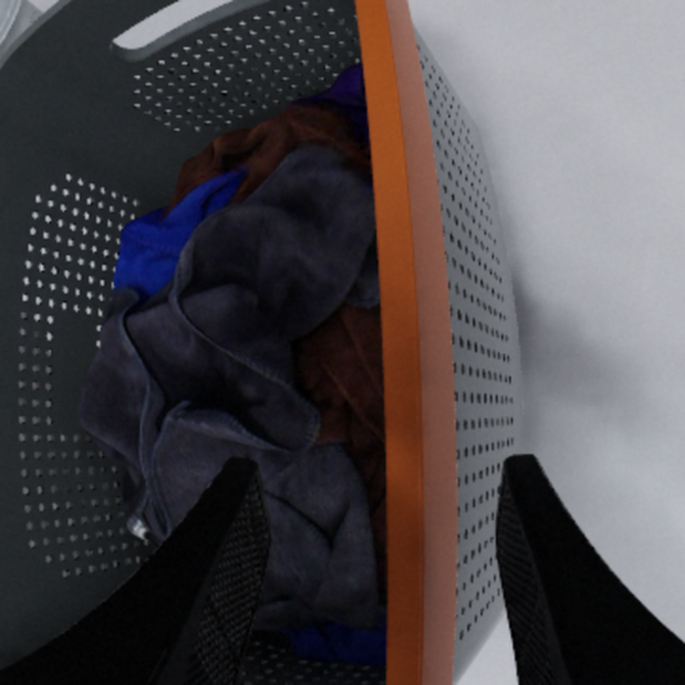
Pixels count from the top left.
(1) Fingertips: closer than 20cm to the blue towel at pixel (150, 260)?
Solution: no
(2) How far away from the fingertips is point (150, 205)?
Solution: 35.8cm
